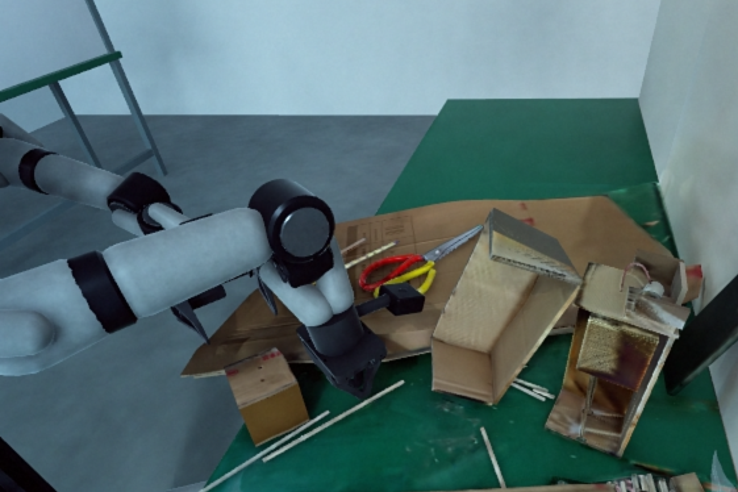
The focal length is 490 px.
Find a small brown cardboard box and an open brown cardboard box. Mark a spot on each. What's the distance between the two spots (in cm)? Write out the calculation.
Small brown cardboard box: pixel (276, 384), depth: about 58.0 cm
Open brown cardboard box: pixel (517, 294), depth: about 59.9 cm
Gap in the image plane: about 30.8 cm
Depth gap = 59.9 - 58.0 = 1.9 cm
Total distance = sqrt(gap in the image plane^2 + depth gap^2) = sqrt(30.8^2 + 1.9^2) = 30.9 cm
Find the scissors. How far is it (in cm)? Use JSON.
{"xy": [451, 245], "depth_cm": 80.3}
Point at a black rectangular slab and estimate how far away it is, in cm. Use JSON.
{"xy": [714, 341], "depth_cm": 55.6}
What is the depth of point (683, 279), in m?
0.429
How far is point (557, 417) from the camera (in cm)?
59.1
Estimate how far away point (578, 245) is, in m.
0.807
